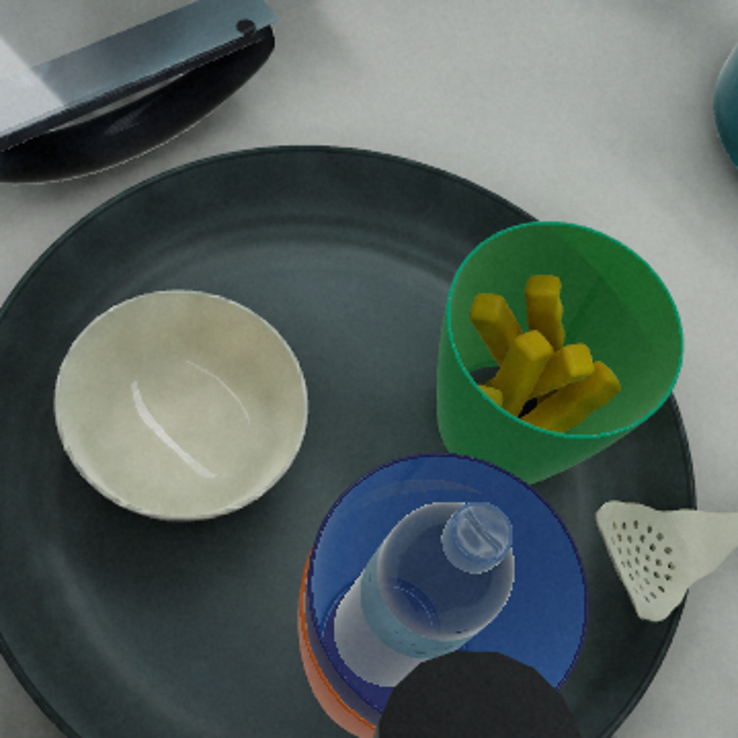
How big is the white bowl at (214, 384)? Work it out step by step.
True size ≈ 8.2 cm
Opposite edges: (55, 406), (307, 406)
Size in the image = 307 - 55 = 252 px
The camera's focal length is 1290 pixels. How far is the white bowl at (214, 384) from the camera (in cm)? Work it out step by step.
Distance from the camera = focal length · true size / size in the image = 1290 · 8.2 / 252 = 42.0 cm
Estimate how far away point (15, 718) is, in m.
0.41
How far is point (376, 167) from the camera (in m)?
0.49
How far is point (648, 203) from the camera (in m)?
0.54
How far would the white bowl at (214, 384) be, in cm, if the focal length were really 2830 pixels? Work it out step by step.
Distance from the camera = focal length · true size / size in the image = 2830 · 8.2 / 252 = 92.1 cm
